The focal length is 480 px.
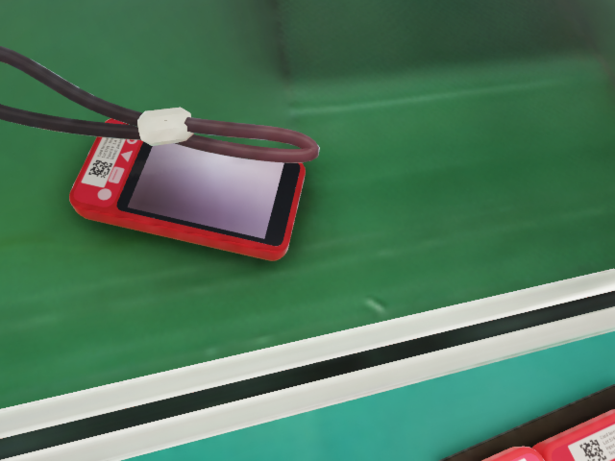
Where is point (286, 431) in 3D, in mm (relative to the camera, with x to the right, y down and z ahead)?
(-10, 102, 243)

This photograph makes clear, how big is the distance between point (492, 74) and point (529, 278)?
163 millimetres

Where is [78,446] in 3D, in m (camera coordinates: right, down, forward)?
(-0.106, 0.100, 0.221)

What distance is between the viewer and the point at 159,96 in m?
0.316

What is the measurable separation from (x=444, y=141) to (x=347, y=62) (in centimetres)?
9.1

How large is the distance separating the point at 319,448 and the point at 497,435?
94 mm

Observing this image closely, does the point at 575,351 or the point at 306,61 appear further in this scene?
the point at 306,61

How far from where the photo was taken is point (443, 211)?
1.001 ft

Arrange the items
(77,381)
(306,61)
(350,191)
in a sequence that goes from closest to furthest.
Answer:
(77,381) < (350,191) < (306,61)

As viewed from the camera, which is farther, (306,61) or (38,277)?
(306,61)

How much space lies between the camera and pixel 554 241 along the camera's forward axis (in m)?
0.306

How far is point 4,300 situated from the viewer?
24.9 centimetres

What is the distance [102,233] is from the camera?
0.271m

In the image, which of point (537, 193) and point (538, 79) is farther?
point (538, 79)

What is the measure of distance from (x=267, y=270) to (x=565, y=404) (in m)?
0.182

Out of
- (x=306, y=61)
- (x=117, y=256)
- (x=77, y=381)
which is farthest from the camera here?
(x=306, y=61)

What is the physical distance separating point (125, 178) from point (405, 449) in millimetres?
207

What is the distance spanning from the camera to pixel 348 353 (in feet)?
0.839

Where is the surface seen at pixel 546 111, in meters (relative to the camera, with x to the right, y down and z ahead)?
(0.176, -0.087, 0.353)

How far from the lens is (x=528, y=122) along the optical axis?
34.6cm

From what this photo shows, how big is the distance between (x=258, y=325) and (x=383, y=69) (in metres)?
0.209

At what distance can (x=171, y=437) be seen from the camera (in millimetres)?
228

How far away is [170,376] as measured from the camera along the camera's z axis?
23.9 centimetres
